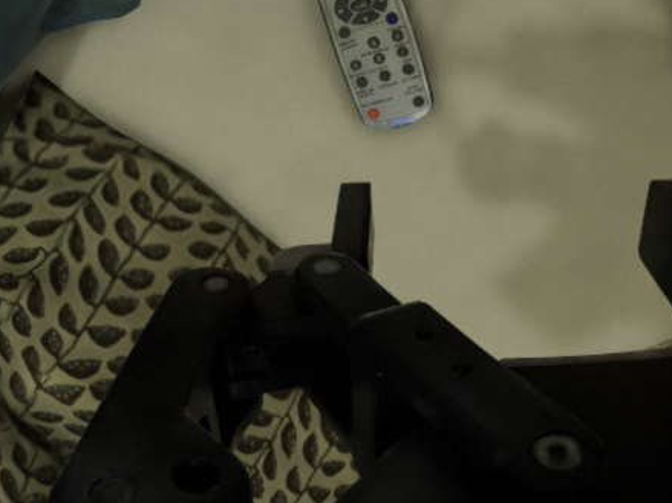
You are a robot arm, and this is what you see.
the point at (69,467)/the silver remote control at (391,89) closer to camera	point at (69,467)
dist the point at (377,64) to the silver remote control at (391,89) (millimeters)	17
the point at (648,496) distance from lens (millimeters)	73
